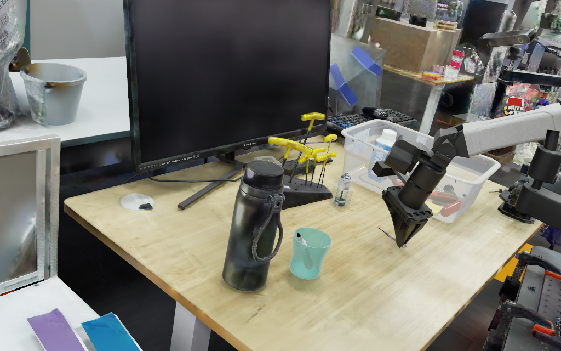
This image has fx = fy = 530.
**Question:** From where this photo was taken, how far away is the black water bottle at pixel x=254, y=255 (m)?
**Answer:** 0.90

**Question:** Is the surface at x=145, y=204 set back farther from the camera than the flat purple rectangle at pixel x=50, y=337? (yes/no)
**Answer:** Yes

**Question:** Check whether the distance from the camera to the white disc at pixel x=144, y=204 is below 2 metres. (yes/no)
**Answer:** Yes

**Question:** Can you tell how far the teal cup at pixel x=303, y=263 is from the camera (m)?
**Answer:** 1.01

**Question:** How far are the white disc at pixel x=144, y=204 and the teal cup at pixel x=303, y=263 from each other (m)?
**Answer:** 0.40

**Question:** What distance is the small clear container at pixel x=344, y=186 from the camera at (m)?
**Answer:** 1.32

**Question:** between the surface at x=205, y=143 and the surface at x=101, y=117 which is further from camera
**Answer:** surface at x=101, y=117

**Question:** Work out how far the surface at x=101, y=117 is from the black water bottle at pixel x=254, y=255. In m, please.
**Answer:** 0.94

